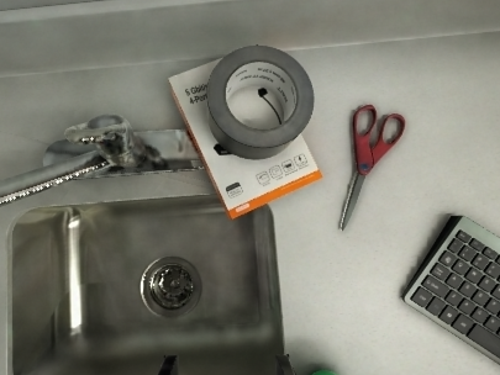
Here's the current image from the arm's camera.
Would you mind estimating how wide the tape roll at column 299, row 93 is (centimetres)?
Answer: Approximately 11.4 centimetres.
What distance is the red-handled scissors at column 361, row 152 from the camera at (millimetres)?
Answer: Close to 371 millimetres.
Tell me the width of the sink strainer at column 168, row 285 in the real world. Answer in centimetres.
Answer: Approximately 7.8 centimetres.
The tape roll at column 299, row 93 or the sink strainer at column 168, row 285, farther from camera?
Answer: The sink strainer is deeper.
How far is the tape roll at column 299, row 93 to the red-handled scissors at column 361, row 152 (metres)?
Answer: The distance is about 0.138 metres.
